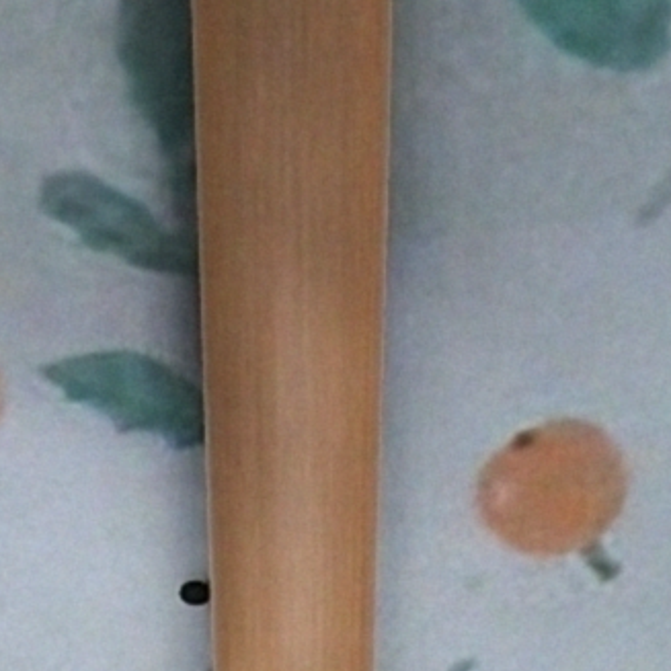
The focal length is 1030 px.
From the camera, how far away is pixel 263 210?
13.2cm

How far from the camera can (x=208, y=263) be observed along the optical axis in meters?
0.14

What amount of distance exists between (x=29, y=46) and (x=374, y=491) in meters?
0.08

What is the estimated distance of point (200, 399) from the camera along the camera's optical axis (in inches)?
6.47

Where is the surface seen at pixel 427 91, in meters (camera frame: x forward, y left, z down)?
(0.155, -0.013, -0.036)

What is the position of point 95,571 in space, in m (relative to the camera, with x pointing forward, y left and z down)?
(0.171, 0.041, 0.040)

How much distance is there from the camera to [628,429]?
171 millimetres

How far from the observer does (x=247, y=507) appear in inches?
5.64

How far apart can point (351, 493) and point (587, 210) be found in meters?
0.06

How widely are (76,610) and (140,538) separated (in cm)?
1.8

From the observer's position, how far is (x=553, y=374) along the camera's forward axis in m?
0.17

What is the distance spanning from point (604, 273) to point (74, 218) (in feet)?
0.27

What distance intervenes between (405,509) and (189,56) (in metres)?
0.08

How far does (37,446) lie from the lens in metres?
0.17

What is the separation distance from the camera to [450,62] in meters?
0.15

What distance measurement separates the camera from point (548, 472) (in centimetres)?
17.2

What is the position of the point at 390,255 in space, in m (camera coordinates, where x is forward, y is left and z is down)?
(0.161, -0.008, -0.012)

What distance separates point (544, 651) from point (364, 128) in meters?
0.10
